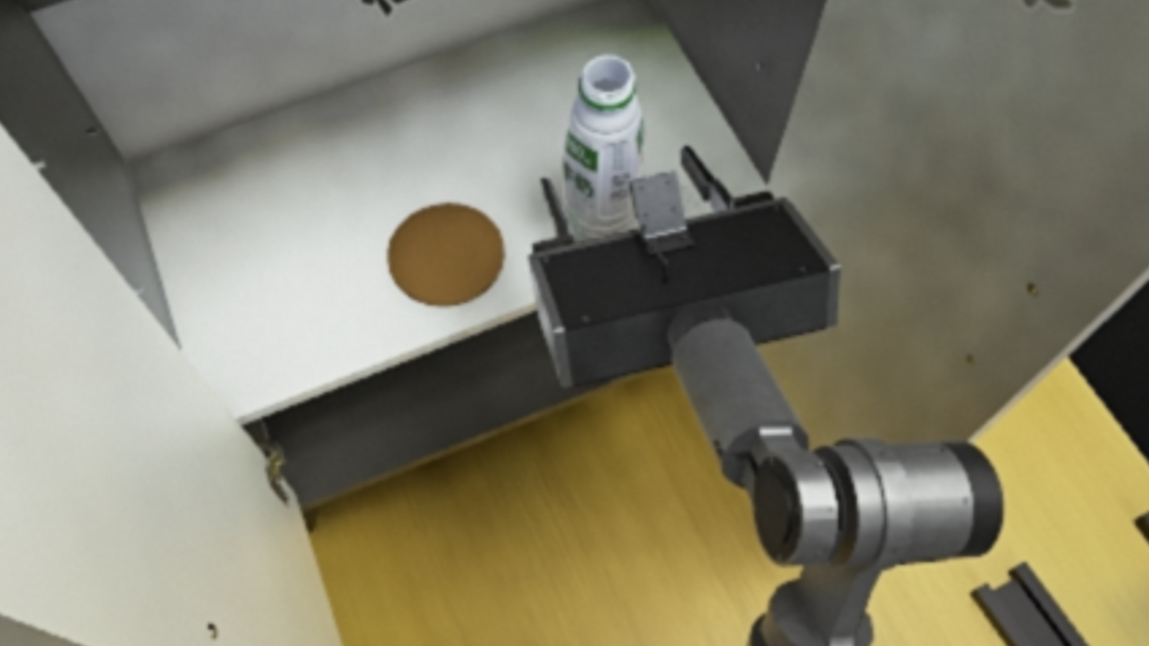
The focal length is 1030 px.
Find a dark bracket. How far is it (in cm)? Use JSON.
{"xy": [1050, 636], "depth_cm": 97.4}
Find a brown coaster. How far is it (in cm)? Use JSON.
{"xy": [452, 266], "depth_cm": 83.2}
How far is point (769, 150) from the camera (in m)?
0.833
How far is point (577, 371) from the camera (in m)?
0.569
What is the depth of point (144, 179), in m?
0.891
